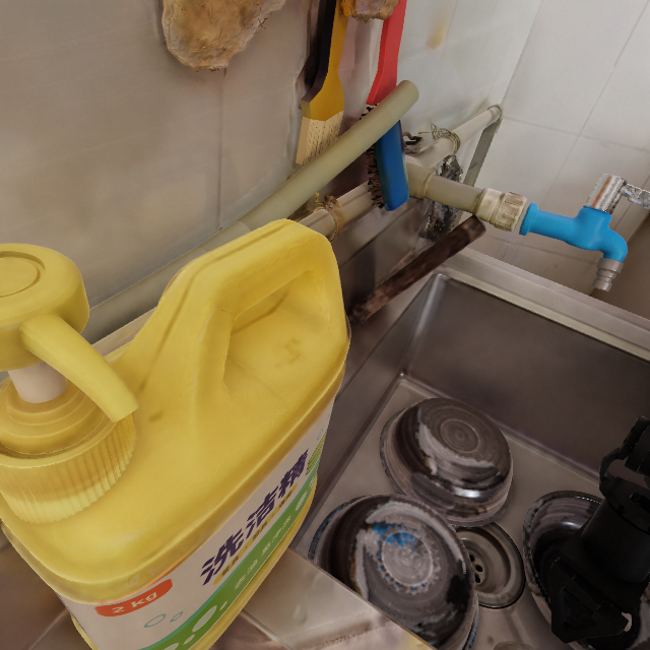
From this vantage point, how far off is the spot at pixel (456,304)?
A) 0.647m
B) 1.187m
A)
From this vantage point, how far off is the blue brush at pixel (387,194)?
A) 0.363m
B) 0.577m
A)
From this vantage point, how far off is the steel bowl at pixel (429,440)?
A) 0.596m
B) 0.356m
A)
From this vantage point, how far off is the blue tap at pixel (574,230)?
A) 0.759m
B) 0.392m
B)
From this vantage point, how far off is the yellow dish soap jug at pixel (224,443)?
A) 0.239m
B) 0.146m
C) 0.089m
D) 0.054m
B)
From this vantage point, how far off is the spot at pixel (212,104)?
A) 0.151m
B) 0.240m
B)
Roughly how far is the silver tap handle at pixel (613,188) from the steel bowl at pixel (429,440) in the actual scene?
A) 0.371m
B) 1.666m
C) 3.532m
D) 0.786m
A)
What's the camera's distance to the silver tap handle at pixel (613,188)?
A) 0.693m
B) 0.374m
B)
